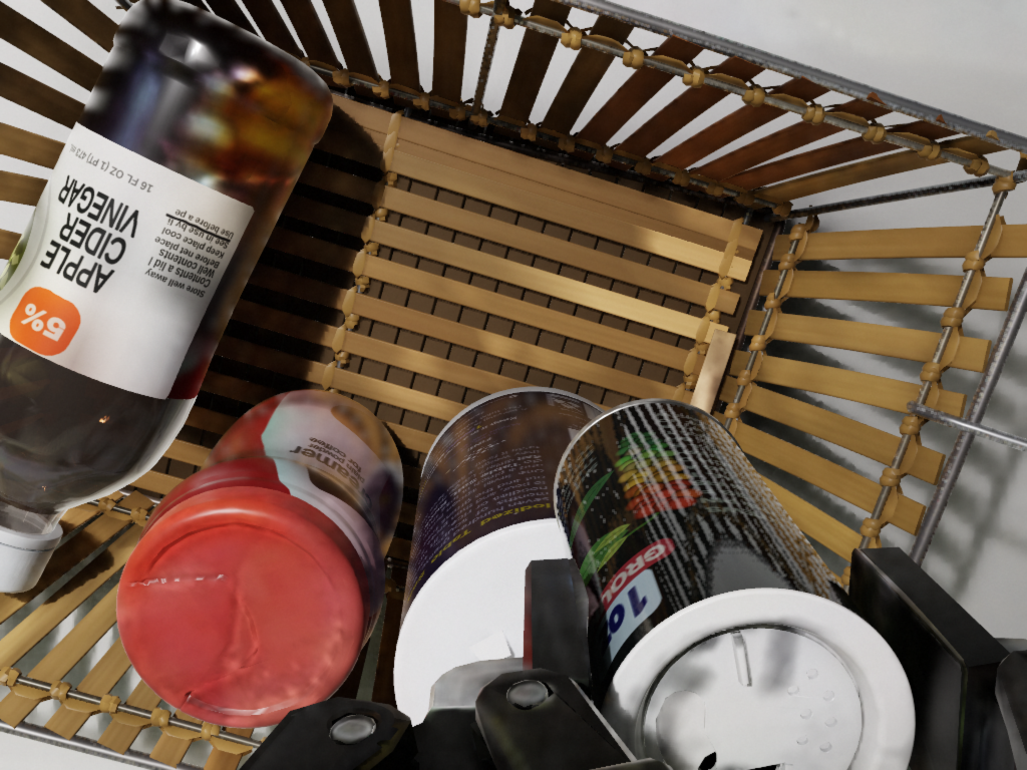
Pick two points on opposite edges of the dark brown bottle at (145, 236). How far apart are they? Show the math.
Actual span ≈ 17.1 cm
Edges: (5, 528), (245, 30)
Span in pixels = sqrt((245 - 5)^2 + (528 - 30)^2) = 553 px
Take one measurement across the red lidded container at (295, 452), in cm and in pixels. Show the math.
Actual span ≈ 6.3 cm
Edges: (209, 454), (391, 541)
Span in pixels = sqrt((391 - 209)^2 + (541 - 454)^2) = 202 px
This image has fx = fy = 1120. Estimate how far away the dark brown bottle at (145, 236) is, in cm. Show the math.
Distance from the camera = focal length * actual span / span in pixels = 1120 * 17.1 / 553 = 34.6 cm
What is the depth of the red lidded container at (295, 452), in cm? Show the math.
Distance from the camera = focal length * actual span / span in pixels = 1120 * 6.3 / 202 = 34.9 cm
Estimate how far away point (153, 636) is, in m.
0.291
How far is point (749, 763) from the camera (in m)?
0.143
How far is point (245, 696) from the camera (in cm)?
29.6
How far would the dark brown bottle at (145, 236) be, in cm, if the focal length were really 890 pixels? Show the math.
Distance from the camera = focal length * actual span / span in pixels = 890 * 17.1 / 553 = 27.5 cm
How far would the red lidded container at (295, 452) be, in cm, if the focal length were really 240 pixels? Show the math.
Distance from the camera = focal length * actual span / span in pixels = 240 * 6.3 / 202 = 7.5 cm
